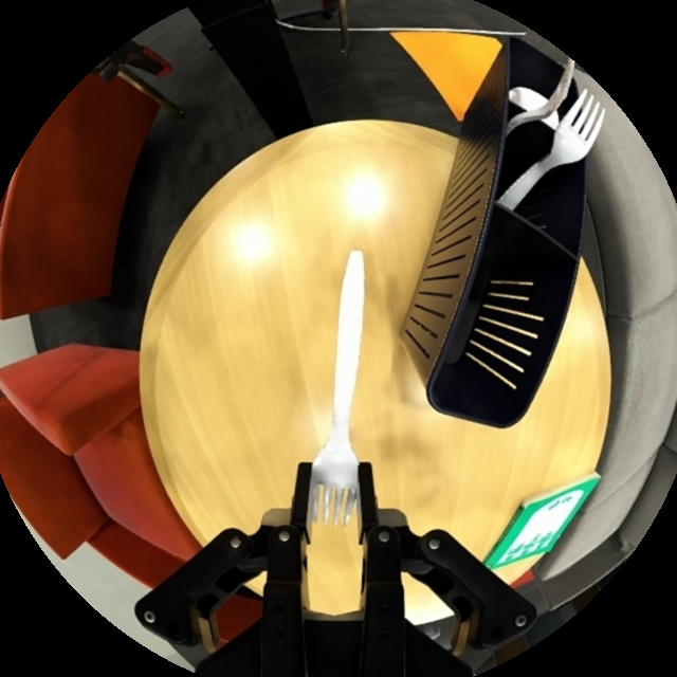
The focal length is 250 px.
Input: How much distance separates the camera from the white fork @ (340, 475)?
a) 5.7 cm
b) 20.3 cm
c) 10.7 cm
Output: c
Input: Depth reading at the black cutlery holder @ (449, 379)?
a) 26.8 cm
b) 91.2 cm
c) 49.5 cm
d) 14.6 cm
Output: d
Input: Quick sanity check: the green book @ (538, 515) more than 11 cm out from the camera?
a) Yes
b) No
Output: a
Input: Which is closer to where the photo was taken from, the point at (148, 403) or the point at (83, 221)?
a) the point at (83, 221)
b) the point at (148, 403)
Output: b
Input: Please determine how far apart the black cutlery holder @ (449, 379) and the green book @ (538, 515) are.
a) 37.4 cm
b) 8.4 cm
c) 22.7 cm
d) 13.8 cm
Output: a
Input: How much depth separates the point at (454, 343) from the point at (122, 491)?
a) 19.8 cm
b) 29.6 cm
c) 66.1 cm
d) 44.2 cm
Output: b
